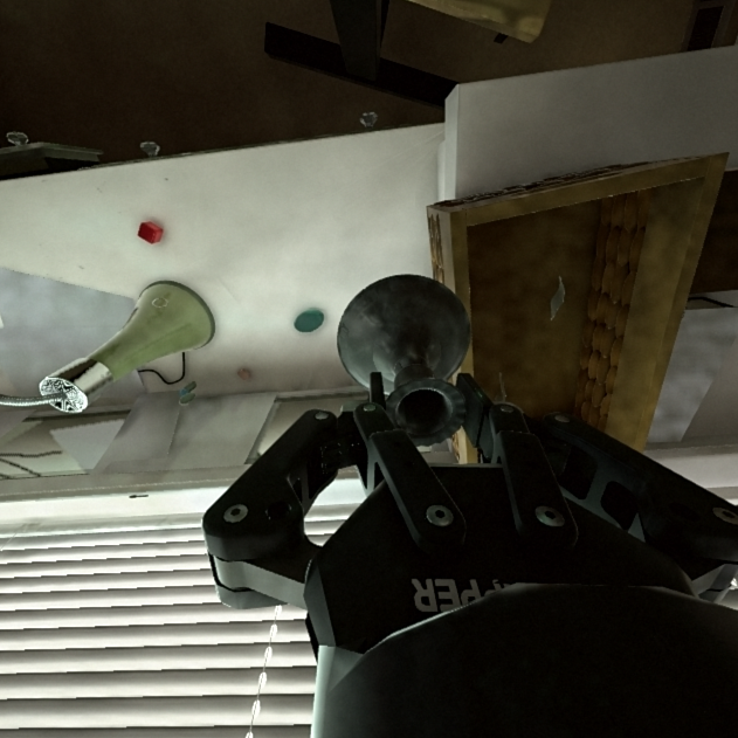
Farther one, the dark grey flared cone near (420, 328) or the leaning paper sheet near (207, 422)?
leaning paper sheet
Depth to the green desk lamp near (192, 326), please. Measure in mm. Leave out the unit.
573
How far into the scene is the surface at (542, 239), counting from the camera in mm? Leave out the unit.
339
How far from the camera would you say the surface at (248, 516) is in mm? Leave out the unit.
75
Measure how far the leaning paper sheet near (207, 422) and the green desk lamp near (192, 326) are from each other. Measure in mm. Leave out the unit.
192
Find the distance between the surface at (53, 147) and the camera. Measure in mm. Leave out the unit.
587
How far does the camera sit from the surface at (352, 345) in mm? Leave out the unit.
217
